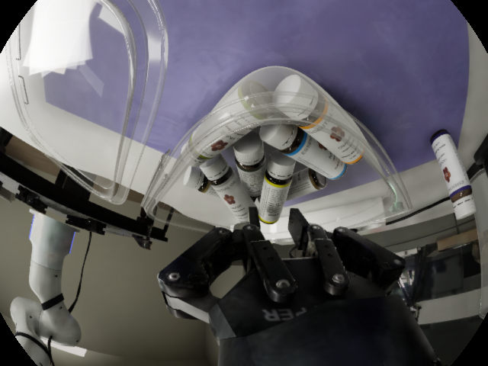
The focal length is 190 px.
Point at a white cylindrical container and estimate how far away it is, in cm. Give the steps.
Position in the image: (270, 192)
Opposite edges: (260, 195), (285, 200)
Apparent size = √((285 - 260)² + (200 - 195)²) = 25 px
True size ≈ 2.3 cm
Depth = focal length · true size / apparent size = 190 · 2.3 / 25 = 17.5 cm
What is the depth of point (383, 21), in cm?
5.1
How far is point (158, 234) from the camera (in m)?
0.556
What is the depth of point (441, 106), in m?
0.081
